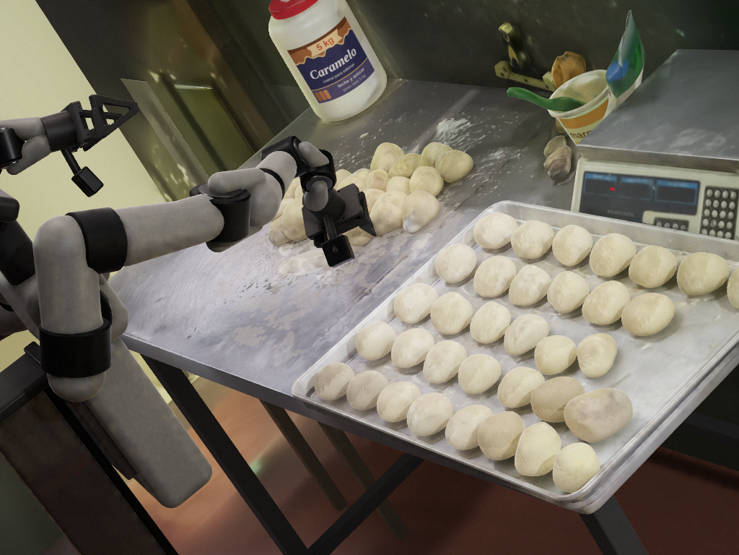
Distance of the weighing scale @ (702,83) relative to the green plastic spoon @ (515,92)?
1 ft
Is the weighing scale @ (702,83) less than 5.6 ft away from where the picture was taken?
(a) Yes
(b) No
b
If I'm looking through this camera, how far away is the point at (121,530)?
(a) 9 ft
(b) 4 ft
a
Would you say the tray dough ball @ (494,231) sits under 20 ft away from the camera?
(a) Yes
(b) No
a
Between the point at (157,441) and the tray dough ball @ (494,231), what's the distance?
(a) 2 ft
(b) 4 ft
a
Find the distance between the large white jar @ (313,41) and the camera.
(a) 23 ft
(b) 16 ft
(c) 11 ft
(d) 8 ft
c
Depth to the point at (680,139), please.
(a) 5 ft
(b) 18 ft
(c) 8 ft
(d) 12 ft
c
